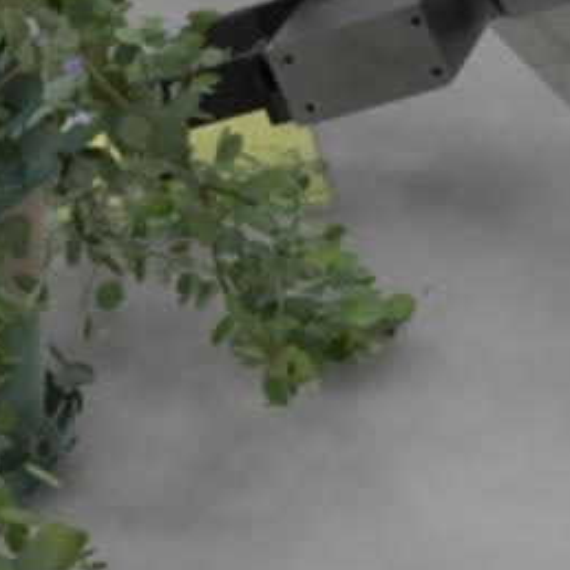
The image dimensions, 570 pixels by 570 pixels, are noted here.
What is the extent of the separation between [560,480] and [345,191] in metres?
0.291

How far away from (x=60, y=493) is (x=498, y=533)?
183 millimetres

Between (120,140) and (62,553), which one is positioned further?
(120,140)

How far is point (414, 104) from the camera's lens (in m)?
1.369

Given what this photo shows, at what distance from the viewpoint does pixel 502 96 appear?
1.378 m

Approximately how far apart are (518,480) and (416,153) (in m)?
0.325

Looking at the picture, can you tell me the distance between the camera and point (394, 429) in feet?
3.490

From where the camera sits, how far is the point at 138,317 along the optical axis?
3.795 feet

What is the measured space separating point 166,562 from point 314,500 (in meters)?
0.074

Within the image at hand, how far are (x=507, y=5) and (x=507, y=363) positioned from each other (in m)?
0.186

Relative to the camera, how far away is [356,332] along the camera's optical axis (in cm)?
108.3

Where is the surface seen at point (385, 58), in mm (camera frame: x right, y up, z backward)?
(48, 108, -1162)

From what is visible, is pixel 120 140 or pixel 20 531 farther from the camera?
pixel 120 140

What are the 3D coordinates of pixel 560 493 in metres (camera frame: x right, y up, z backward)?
(0.114, -0.086, -1.017)

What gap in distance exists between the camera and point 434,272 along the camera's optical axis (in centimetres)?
119.1

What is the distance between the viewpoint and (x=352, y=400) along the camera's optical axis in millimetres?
1086

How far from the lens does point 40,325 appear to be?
40.21 inches

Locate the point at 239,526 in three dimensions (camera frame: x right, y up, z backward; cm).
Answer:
(-1.8, -9.8, -99.9)

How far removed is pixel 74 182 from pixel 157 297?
0.548ft

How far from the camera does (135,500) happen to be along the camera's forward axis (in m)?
1.017
